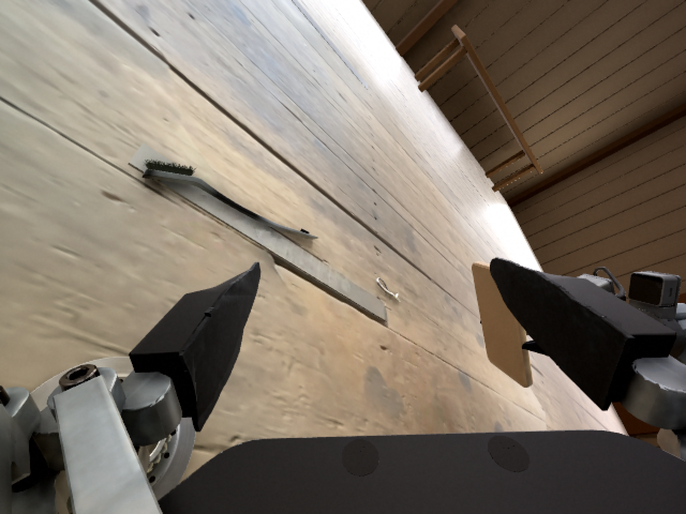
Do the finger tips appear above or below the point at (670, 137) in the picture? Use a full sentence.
In the picture, the finger tips are below the point at (670, 137).

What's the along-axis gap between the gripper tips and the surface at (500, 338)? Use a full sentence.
Along where the gripper points, the separation between its tips and the surface at (500, 338) is 0.202 metres.

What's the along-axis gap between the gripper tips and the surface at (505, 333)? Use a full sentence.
Along where the gripper points, the separation between its tips and the surface at (505, 333) is 0.192 metres.

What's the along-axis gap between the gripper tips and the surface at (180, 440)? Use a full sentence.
Along where the gripper points, the separation between its tips and the surface at (180, 440) is 0.033 metres.

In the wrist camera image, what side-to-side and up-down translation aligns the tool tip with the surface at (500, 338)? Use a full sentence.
Aiming the tool tip at the surface at (500, 338) without moving forward requires 0.193 metres to the right and 0.195 metres down.

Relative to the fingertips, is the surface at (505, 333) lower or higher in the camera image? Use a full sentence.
The surface at (505, 333) is lower in the camera image.

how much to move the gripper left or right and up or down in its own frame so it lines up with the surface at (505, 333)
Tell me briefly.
Shift 0.192 metres to the right and 0.179 metres down.

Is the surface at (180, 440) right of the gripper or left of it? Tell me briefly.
Measured against the claw, the surface at (180, 440) lies left.

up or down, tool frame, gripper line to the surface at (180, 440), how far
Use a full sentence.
Relative to where the jaws point in the wrist view, the surface at (180, 440) is 0.156 metres down.

